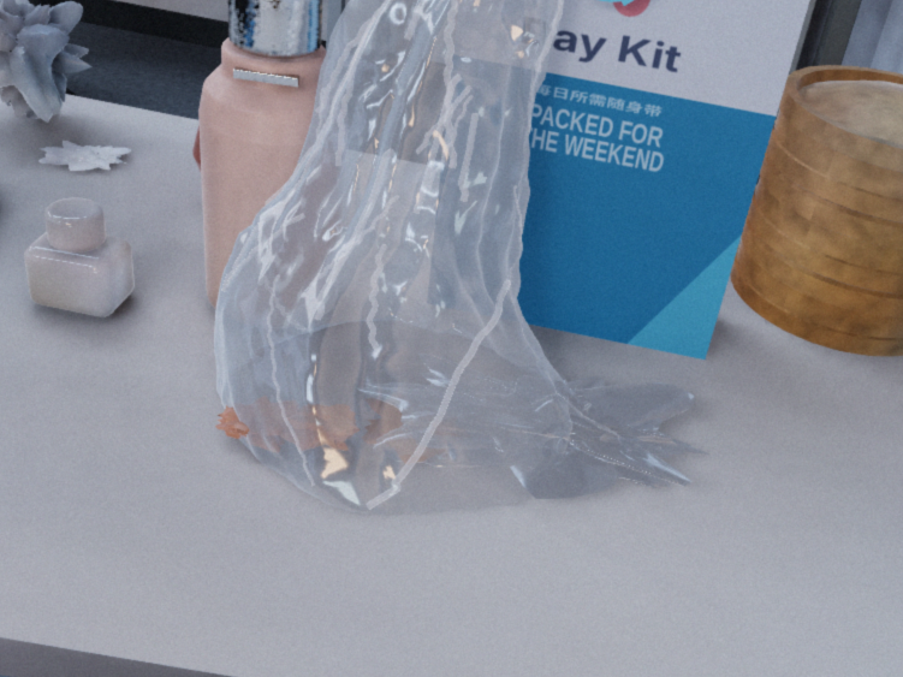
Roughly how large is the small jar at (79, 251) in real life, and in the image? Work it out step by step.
True size ≈ 6.7 cm
Edges: (79, 198), (79, 312)
Size in pixels = 312 - 198 = 114 px
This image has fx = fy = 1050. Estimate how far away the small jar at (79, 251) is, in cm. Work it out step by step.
Distance from the camera = focal length × true size / size in pixels = 1050 × 6.7 / 114 = 61.7 cm
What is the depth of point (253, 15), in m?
0.549
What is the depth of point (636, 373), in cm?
65.9
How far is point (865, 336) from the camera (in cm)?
70.7
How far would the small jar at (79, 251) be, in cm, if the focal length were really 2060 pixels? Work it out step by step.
Distance from the camera = focal length × true size / size in pixels = 2060 × 6.7 / 114 = 121.1 cm
